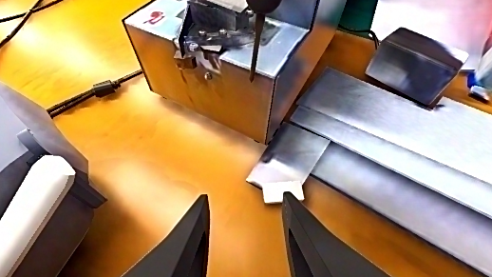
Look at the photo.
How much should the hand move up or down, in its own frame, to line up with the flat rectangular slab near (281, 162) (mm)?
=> down by 33 mm
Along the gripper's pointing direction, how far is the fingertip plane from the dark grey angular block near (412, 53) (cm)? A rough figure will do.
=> about 14 cm
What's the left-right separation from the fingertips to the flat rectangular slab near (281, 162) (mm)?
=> right by 31 mm
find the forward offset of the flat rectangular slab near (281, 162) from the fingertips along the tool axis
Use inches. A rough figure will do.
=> about 3 in
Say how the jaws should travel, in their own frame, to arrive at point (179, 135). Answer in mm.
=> left by 54 mm; down by 28 mm; forward by 108 mm
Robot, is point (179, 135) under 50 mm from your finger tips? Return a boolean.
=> false
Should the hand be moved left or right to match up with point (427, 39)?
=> right
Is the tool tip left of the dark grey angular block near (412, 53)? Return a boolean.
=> true
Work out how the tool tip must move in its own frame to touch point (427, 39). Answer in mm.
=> right by 175 mm; up by 43 mm; forward by 163 mm
